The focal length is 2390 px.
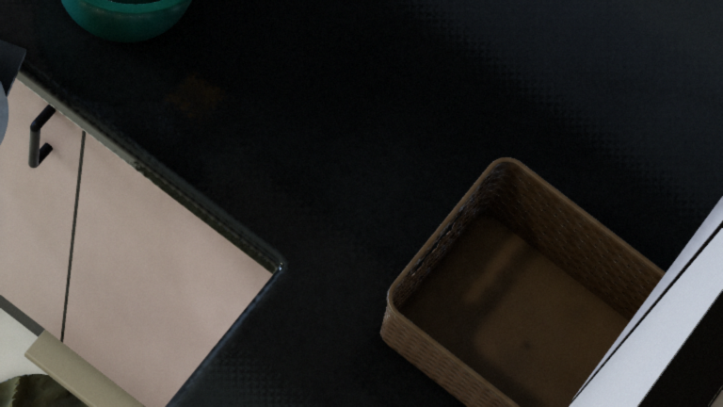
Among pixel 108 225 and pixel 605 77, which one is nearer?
pixel 605 77

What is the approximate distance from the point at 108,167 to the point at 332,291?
0.936ft

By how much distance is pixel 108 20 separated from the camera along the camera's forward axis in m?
2.08

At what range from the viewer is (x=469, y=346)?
2.09 meters

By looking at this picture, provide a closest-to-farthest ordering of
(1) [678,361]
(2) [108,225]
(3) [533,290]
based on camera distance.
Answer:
(1) [678,361]
(3) [533,290]
(2) [108,225]

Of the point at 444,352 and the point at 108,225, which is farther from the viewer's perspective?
the point at 108,225

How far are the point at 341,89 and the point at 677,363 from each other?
4.633ft

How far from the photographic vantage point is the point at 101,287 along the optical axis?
8.376ft

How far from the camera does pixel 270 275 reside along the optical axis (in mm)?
2192

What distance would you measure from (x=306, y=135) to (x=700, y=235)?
817mm

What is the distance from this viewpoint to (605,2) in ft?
7.30

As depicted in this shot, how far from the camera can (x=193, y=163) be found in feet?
6.92

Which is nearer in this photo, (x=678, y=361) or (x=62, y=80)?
(x=678, y=361)

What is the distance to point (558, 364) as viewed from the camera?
2092mm

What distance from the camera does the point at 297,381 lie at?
205.4cm

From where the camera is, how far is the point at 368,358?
207.0 centimetres

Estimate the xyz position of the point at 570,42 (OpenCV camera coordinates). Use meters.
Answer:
(0.193, -0.148, 2.206)

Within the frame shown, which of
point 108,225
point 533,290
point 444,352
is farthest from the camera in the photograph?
point 108,225

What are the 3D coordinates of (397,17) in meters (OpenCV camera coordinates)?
(0.033, -0.170, 2.189)

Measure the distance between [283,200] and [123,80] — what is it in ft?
0.59

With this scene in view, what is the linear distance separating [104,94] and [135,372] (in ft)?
2.20

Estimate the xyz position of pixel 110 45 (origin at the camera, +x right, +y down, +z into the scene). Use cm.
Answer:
(-22.4, -14.1, 213.7)

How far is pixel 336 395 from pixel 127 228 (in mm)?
384
